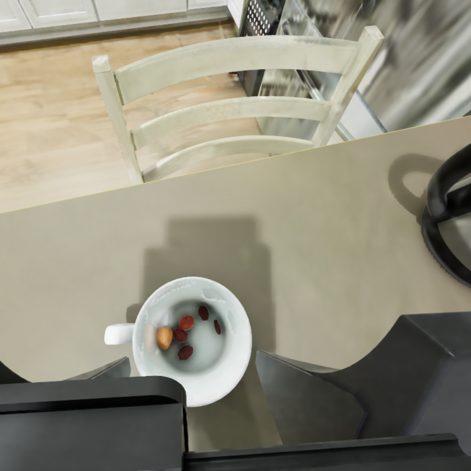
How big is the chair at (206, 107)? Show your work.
True size ≈ 43.8 cm
Endpoints: (111, 120), (356, 88)
Size in the image = √((356 - 111)² + (120 - 88)²) = 247 px
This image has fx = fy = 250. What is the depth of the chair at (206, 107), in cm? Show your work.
Depth = focal length · true size / size in the image = 250 · 43.8 / 247 = 44.3 cm
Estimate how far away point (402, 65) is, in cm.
63.3
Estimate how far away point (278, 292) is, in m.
0.276
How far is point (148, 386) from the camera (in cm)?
3.6
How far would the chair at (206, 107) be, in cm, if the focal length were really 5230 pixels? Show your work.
Depth = focal length · true size / size in the image = 5230 · 43.8 / 247 = 927.4 cm
